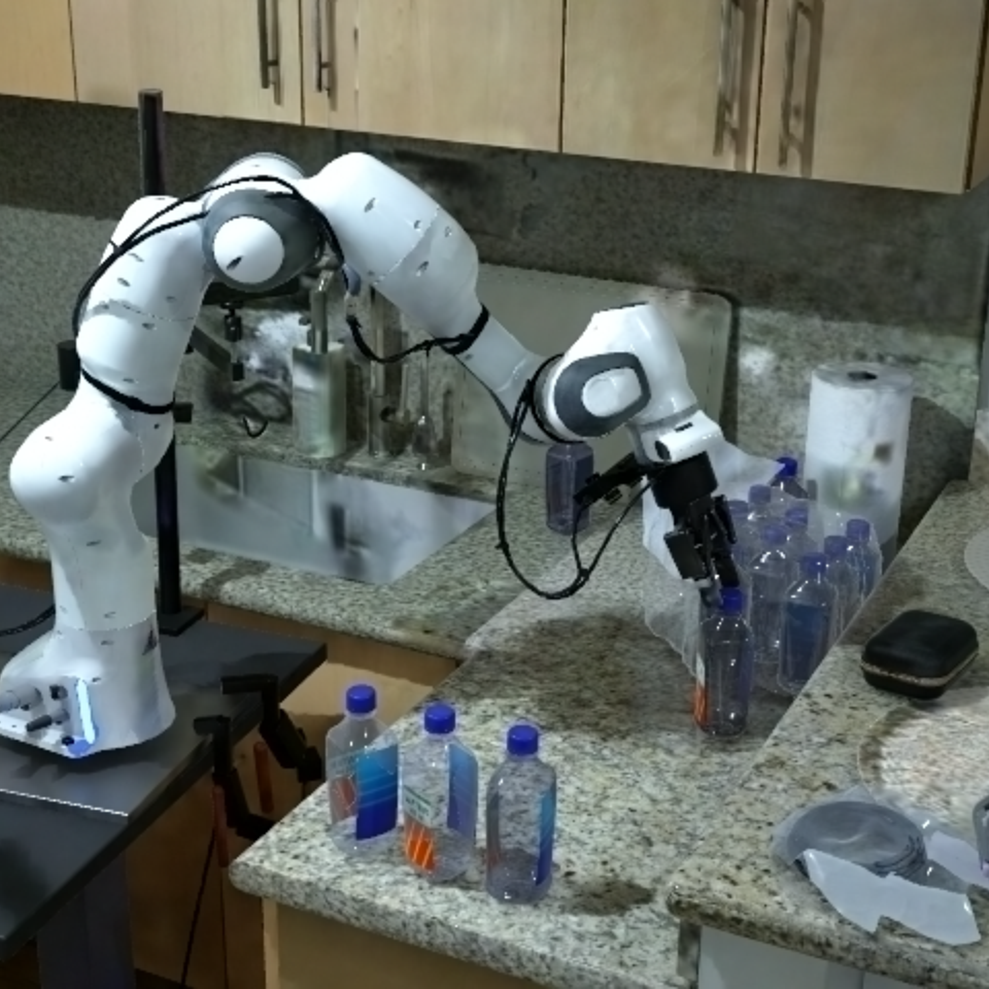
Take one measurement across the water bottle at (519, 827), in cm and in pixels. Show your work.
Physical span ≈ 6.7 cm
Edge pixels: (486, 827), (554, 827)
Span in the image = 554 - 486 = 68 px
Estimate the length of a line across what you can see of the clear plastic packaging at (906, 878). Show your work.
Physical span ≈ 19.7 cm
Edge pixels: (802, 807), (976, 926)
Span in the image = √((976 - 802)² + (926 - 807)²) = 211 px
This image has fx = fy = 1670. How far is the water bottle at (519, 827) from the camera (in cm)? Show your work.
Depth = focal length · physical span / span in the image = 1670 · 6.7 / 68 = 164.5 cm
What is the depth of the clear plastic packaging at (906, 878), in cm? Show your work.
Depth = focal length · physical span / span in the image = 1670 · 19.7 / 211 = 155.9 cm
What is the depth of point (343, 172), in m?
1.683
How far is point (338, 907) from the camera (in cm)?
166.1
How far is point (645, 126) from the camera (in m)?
2.191
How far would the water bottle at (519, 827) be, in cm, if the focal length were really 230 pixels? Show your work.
Depth = focal length · physical span / span in the image = 230 · 6.7 / 68 = 22.7 cm
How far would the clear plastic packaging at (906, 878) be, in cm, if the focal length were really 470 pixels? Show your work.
Depth = focal length · physical span / span in the image = 470 · 19.7 / 211 = 43.9 cm
